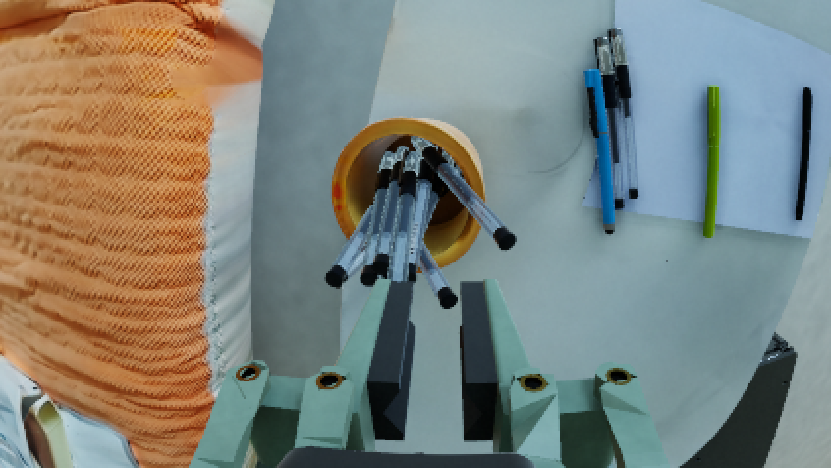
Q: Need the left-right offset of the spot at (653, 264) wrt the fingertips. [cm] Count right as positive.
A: +20.2
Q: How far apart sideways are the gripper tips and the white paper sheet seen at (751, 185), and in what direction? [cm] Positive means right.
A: +30.7
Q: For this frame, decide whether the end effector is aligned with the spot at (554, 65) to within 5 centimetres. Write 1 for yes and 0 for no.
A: 0
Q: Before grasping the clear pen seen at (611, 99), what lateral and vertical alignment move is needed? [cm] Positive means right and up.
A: [+14.2, +5.6]
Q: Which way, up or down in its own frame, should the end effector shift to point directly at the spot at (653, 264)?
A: down
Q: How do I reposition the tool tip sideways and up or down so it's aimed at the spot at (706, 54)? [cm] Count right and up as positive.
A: [+24.2, +10.6]
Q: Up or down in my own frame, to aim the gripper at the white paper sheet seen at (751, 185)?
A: down
